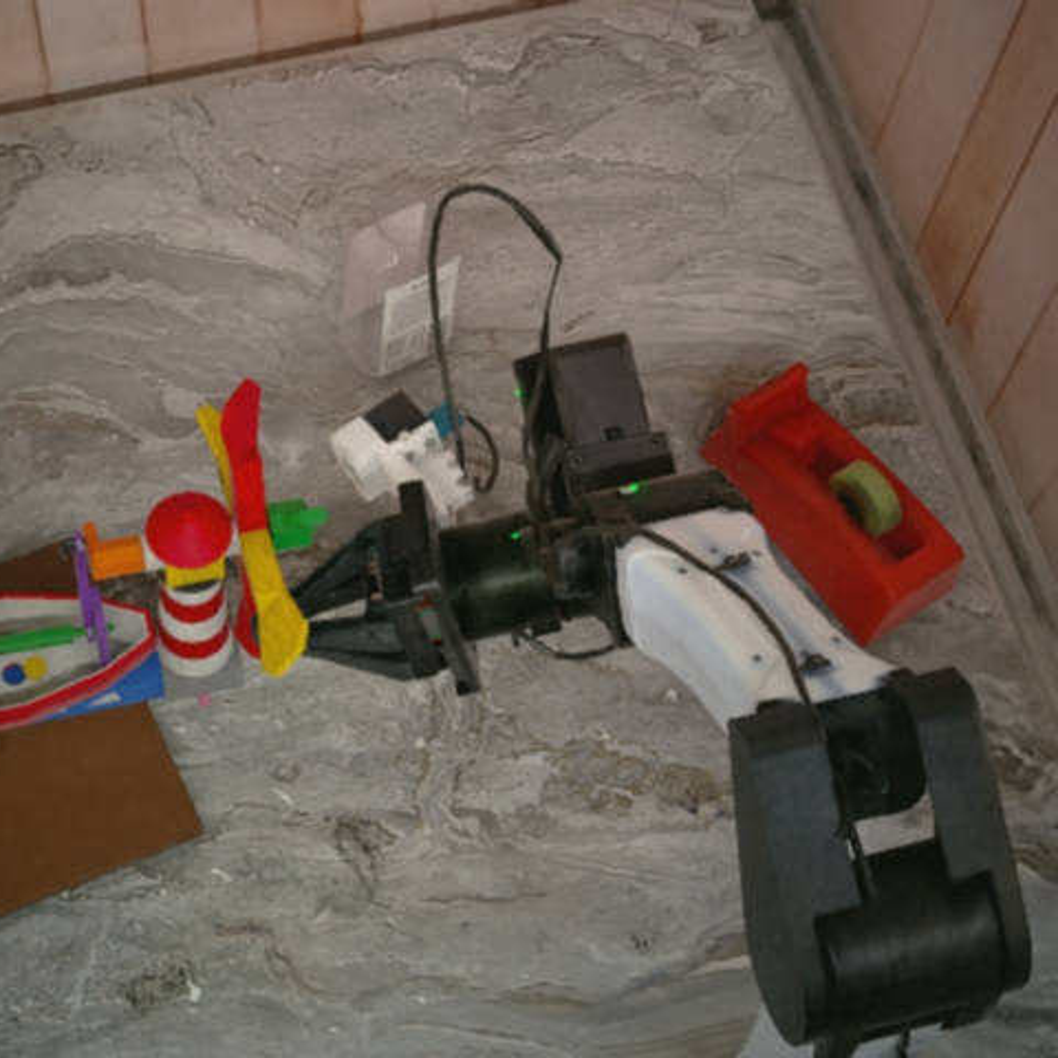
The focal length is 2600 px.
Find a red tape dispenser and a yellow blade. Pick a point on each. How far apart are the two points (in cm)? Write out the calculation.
Red tape dispenser: pixel (922, 556), depth ≈ 141.6 cm
Yellow blade: pixel (283, 629), depth ≈ 119.7 cm
Gap across the image ≈ 34.3 cm
Depth gap = 141.6 - 119.7 = 21.9 cm
Total distance = sqrt(gap across the image^2 + depth gap^2) = sqrt(34.3^2 + 21.9^2) = 40.7 cm
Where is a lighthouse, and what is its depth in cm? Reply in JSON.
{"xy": [184, 530], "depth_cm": 122.2}
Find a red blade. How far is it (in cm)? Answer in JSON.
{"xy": [250, 501], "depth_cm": 122.6}
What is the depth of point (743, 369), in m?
1.533
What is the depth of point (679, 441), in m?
1.510
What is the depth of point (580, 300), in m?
1.551
